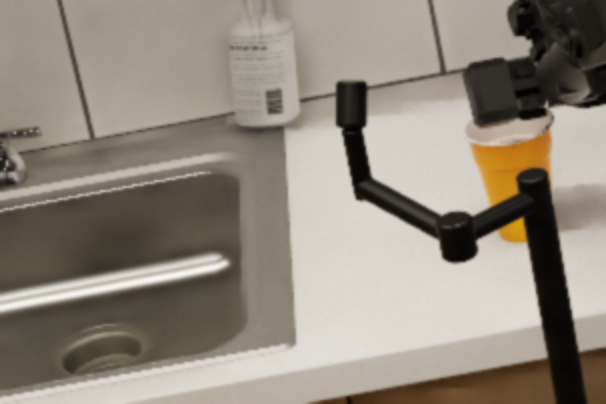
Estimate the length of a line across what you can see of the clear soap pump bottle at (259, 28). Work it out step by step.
True size ≈ 7.2 cm
Endpoints: (230, 31), (293, 25)
Size in the image = sqrt((293 - 230)^2 + (31 - 25)^2) = 63 px
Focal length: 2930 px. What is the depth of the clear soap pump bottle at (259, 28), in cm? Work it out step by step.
Depth = focal length * true size / size in the image = 2930 * 7.2 / 63 = 334.9 cm
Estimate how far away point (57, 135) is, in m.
3.314
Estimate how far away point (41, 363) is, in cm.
312.7
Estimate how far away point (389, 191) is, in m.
2.238
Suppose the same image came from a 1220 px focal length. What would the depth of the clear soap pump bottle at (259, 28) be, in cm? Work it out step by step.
Depth = focal length * true size / size in the image = 1220 * 7.2 / 63 = 139.4 cm
